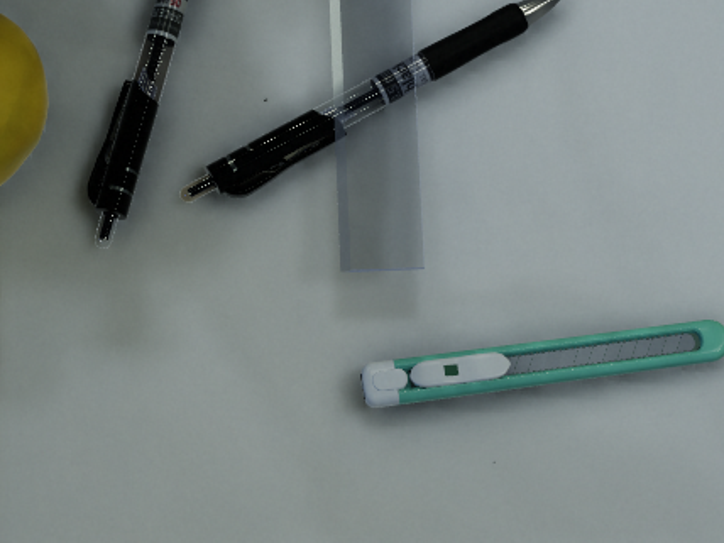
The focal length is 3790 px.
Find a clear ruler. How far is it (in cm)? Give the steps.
Position in the image: (386, 225)
Opposite edges: (331, 64), (414, 61)
Size in the image = sqrt((414 - 331)^2 + (64 - 61)^2) = 83 px
True size ≈ 2.8 cm
Distance from the camera = focal length * true size / size in the image = 3790 * 2.8 / 83 = 127.9 cm
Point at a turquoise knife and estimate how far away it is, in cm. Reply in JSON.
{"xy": [650, 344], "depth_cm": 128.6}
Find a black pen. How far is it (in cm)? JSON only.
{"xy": [166, 16], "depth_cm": 130.4}
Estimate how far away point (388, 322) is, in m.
1.288
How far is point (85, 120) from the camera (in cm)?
130.2
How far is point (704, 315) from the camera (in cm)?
129.7
